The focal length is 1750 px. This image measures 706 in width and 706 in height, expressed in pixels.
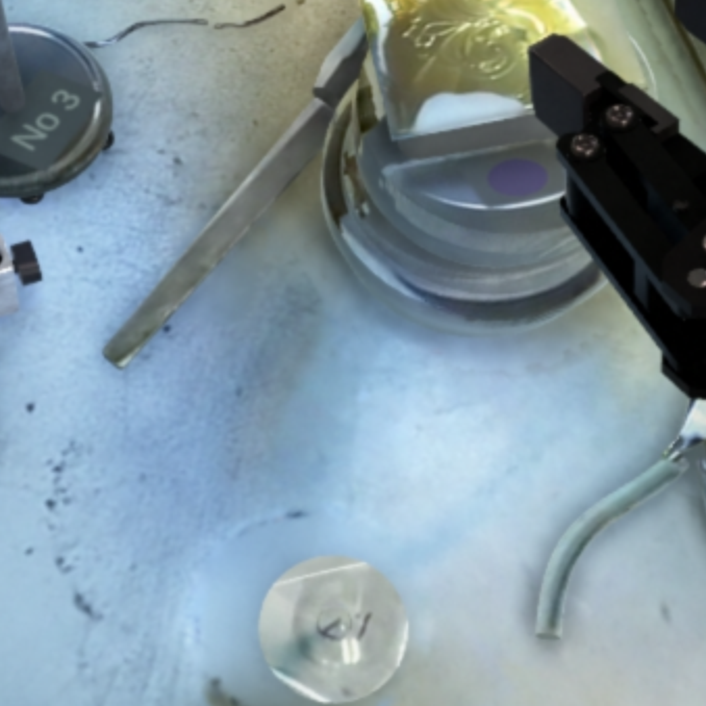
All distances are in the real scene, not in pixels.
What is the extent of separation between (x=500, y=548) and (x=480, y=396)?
0.06 m

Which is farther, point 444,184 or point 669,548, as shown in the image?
point 669,548

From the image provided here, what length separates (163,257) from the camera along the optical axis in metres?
0.64

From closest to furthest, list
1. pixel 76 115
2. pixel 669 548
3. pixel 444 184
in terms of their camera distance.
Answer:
pixel 444 184 → pixel 669 548 → pixel 76 115

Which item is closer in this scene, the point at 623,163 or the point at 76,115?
the point at 623,163

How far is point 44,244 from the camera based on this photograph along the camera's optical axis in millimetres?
635

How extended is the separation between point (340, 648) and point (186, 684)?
5.2 centimetres

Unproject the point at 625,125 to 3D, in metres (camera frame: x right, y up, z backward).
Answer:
(0.050, 0.042, -0.320)

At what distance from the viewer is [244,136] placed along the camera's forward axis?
65.6 cm

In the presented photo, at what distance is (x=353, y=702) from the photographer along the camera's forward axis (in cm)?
57.7

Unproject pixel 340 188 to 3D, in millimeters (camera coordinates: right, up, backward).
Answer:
(-4, 57, -604)

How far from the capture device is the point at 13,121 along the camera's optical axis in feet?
2.10

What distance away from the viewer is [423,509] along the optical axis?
0.60 m

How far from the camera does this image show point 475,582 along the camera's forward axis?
594 mm

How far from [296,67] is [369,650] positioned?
0.23m

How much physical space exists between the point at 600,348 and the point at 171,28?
0.677 feet

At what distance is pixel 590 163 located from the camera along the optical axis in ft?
1.03
